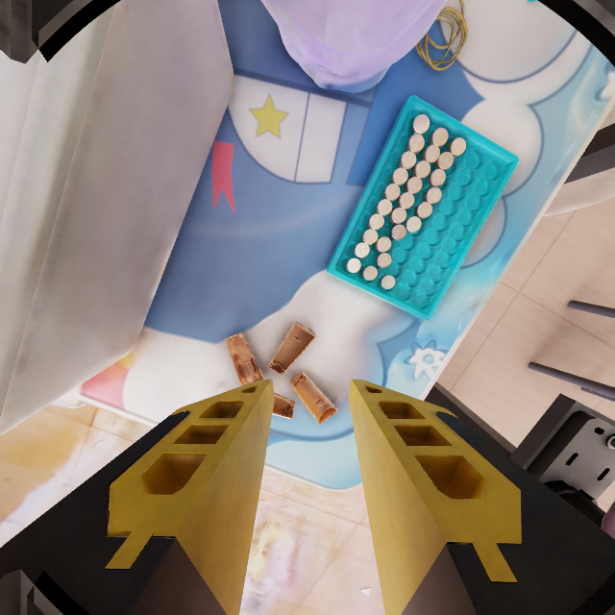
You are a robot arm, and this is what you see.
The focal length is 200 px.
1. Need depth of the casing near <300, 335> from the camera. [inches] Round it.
7 in
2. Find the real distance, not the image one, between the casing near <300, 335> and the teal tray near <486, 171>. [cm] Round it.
19 cm
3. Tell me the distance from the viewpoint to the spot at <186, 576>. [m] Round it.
0.03 m
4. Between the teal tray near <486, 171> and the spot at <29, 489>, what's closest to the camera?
the teal tray near <486, 171>
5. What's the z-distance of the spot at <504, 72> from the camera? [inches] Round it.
6 in
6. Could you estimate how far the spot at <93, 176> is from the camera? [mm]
81 mm
